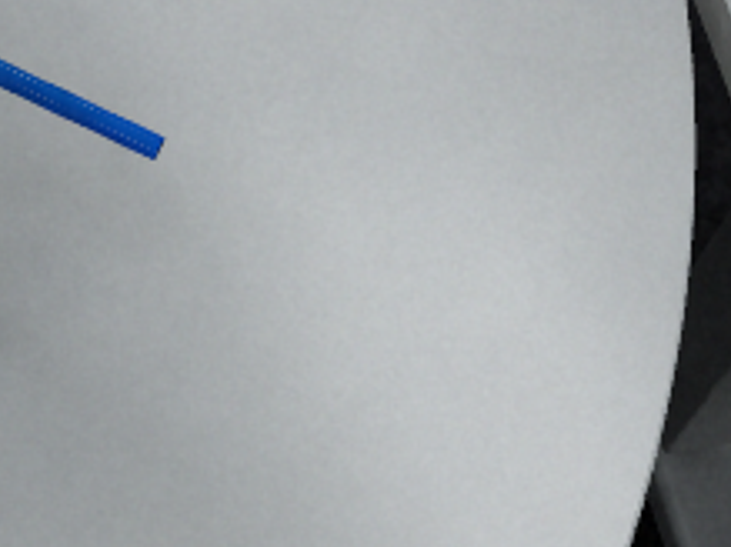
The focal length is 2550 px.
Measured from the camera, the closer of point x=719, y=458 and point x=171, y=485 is point x=171, y=485.
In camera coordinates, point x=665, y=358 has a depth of 924 mm.
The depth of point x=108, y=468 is 862 mm.
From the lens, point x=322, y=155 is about 935 mm away.
